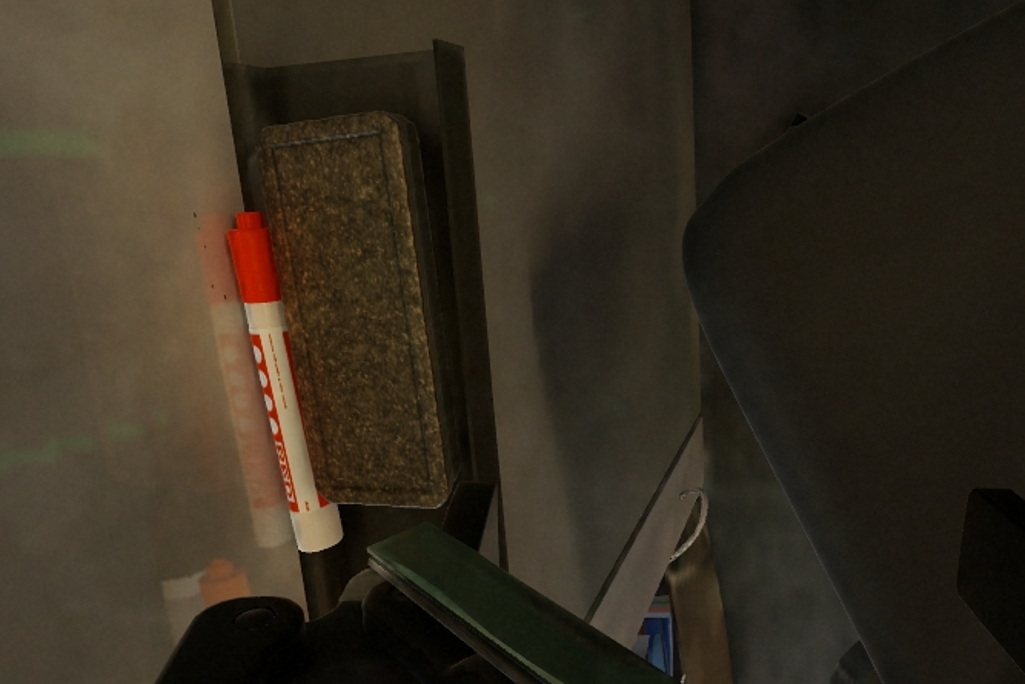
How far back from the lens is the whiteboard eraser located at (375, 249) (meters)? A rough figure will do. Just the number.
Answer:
0.26
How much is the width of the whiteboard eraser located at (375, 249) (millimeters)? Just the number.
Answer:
51
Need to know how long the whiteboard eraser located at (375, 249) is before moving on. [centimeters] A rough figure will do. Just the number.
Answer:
13
